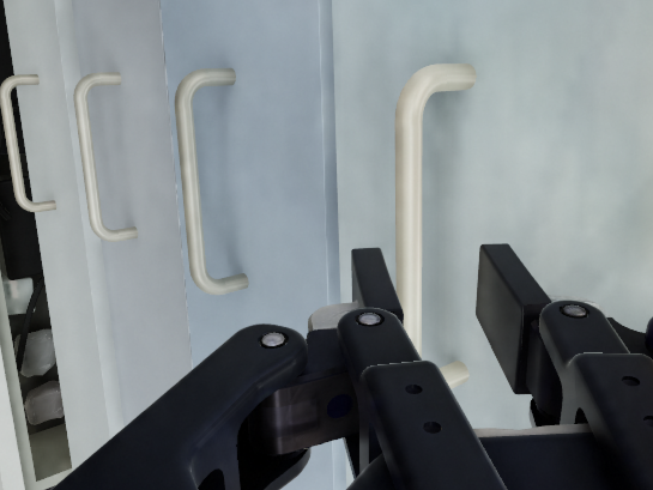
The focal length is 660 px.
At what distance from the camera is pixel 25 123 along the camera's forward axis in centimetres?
57.5

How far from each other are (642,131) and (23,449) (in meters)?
0.662

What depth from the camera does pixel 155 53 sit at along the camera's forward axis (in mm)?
373

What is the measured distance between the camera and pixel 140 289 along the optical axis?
0.458 metres

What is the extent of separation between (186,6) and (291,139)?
10.8cm

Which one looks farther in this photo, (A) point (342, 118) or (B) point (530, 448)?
(A) point (342, 118)

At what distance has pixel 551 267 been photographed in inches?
7.59

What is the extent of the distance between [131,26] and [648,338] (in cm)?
35.5

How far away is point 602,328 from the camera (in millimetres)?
117

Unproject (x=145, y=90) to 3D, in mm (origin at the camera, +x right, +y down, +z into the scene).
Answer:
(-108, -92, 392)

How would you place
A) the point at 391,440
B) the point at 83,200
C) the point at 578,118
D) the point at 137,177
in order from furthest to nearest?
the point at 83,200, the point at 137,177, the point at 578,118, the point at 391,440

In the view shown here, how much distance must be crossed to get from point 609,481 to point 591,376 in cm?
1.6

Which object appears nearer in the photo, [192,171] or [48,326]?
[192,171]

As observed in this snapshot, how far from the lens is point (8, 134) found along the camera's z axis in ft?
1.688

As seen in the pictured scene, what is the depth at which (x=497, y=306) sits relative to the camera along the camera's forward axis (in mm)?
150

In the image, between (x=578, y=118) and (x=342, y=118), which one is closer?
(x=578, y=118)

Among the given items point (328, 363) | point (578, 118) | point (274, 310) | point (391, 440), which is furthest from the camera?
point (274, 310)

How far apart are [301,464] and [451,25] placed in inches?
5.71

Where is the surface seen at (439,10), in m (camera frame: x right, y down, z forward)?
(0.036, -0.075, 0.208)

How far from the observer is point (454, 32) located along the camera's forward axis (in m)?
0.205

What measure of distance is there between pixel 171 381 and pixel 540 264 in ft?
1.024

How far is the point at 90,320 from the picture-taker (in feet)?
1.732

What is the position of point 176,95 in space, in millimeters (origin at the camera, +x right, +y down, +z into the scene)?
(-67, -67, 294)
